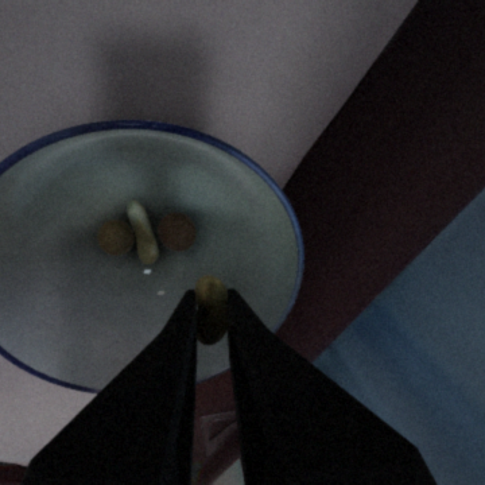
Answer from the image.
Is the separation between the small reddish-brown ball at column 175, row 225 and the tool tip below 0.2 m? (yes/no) yes
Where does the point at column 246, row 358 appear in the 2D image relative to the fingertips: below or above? below
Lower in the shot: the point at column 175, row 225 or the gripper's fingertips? the gripper's fingertips
